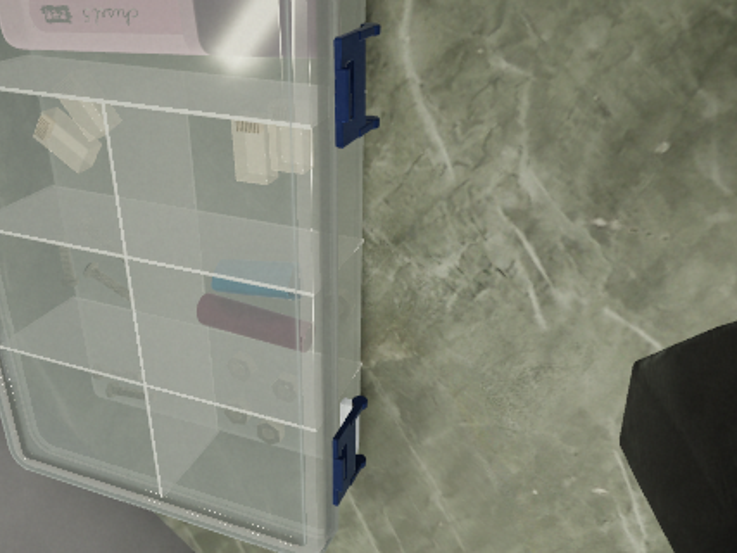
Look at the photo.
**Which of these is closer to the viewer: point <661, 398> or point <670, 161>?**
point <661, 398>

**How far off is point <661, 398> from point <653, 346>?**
14.2 cm

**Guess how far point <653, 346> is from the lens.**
22.4 cm

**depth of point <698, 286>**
21.2 cm

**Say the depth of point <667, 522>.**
8.8 cm

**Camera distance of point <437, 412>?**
26.4 cm

